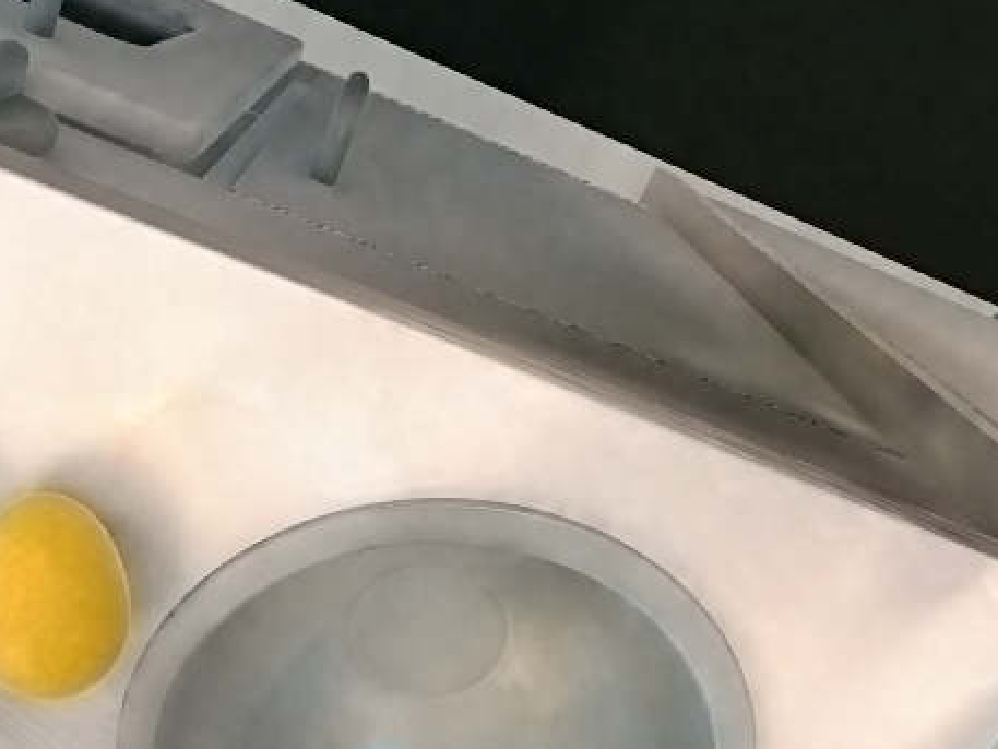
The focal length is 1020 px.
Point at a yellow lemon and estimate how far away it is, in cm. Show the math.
Position in the image: (51, 619)
Endpoints: (49, 493), (49, 700)
Size in the image = 700 − 493 = 207 px
Actual size ≈ 4.2 cm
Distance from the camera = focal length × actual size ÷ size in the image = 1020 × 4.2 ÷ 207 = 20.7 cm
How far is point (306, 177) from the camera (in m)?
0.341
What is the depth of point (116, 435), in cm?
21.9
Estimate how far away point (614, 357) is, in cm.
29.5
